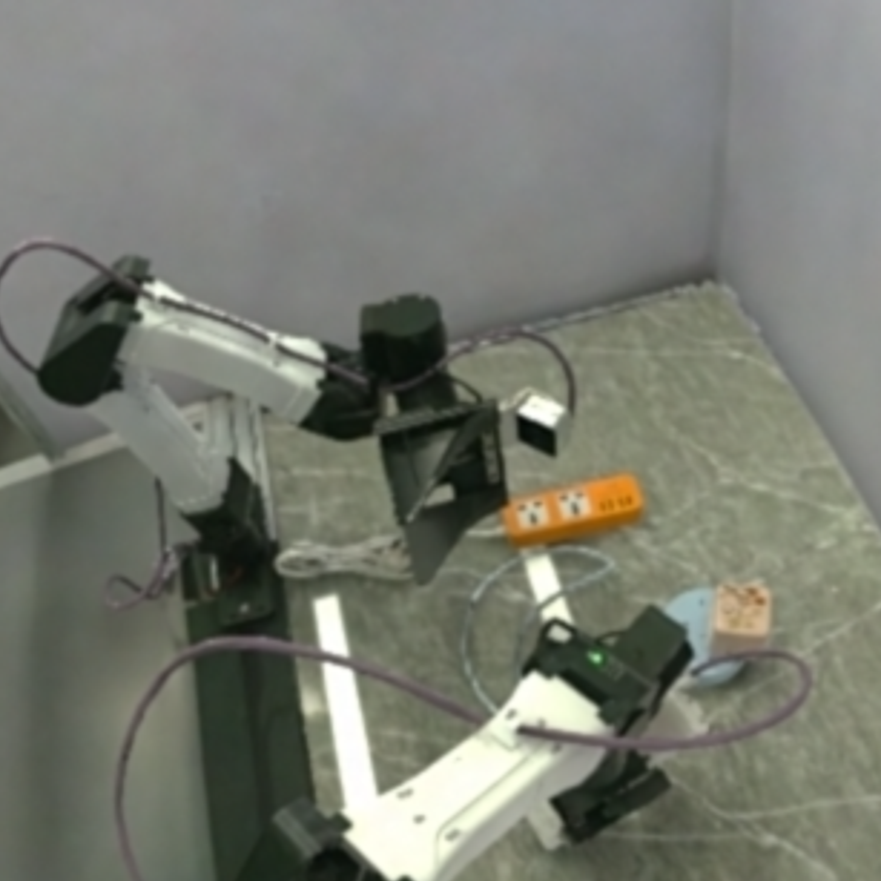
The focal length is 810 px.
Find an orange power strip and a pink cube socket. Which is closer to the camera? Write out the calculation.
Orange power strip: pixel (520, 532), depth ≈ 90.1 cm
Pink cube socket: pixel (750, 621), depth ≈ 71.6 cm
Depths: 71.6 < 90.1
Closer: pink cube socket
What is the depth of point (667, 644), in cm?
55.0
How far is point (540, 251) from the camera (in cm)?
106.1
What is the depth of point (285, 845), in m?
0.367
